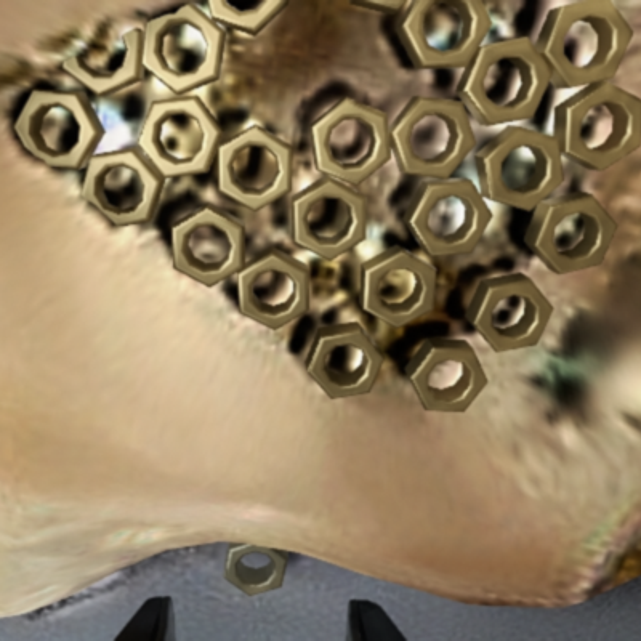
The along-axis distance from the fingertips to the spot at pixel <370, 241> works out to 0.3 inches.
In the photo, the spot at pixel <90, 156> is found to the left of the gripper.
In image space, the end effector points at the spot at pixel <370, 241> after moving up.
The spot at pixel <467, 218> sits 2.4 inches from the gripper's fingertips.
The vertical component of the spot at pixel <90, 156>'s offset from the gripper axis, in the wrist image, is 2.5 inches up.
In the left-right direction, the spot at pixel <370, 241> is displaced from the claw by 0.5 inches right.
